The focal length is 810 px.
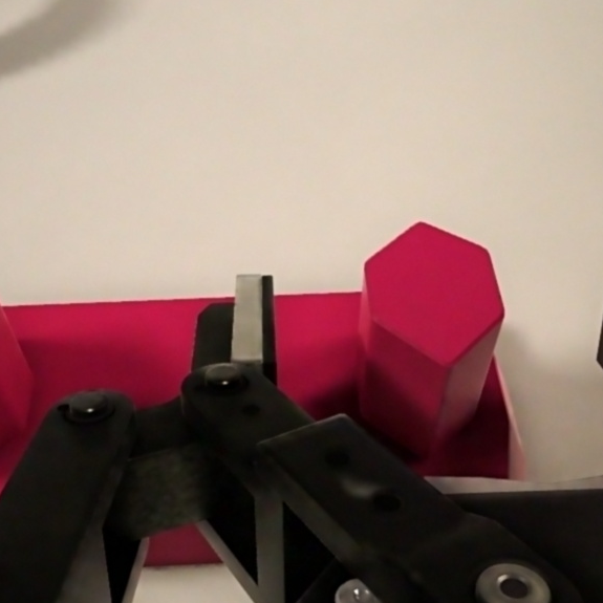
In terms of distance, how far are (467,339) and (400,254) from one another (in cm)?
2.3

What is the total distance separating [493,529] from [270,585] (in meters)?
0.036

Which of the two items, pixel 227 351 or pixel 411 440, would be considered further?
pixel 411 440

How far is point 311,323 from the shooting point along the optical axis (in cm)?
19.2

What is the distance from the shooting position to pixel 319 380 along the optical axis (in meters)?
0.181

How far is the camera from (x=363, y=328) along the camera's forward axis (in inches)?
6.41

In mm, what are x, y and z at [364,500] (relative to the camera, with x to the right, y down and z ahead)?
(7, 21, 87)

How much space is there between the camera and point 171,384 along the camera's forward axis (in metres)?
0.181

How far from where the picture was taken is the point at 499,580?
0.236 ft

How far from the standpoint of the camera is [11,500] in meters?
0.095

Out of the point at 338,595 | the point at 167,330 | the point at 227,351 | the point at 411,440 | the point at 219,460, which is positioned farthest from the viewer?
the point at 167,330

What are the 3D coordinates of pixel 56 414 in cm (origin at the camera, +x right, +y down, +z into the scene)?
(-3.4, 1.6, 11.2)

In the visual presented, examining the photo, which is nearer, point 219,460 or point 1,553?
point 1,553

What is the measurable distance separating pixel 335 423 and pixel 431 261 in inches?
2.56

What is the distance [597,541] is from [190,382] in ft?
0.195

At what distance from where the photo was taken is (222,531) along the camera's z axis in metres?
0.118

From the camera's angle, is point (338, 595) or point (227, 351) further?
point (227, 351)

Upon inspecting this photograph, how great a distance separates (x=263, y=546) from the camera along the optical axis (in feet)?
0.338

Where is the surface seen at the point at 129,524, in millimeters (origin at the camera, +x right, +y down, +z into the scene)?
(-24, 31, 114)

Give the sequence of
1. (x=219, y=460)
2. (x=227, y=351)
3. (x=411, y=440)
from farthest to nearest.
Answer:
(x=411, y=440), (x=227, y=351), (x=219, y=460)

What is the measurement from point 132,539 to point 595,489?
63 millimetres

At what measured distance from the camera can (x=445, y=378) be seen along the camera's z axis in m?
0.146

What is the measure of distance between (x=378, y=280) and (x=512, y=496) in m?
0.066
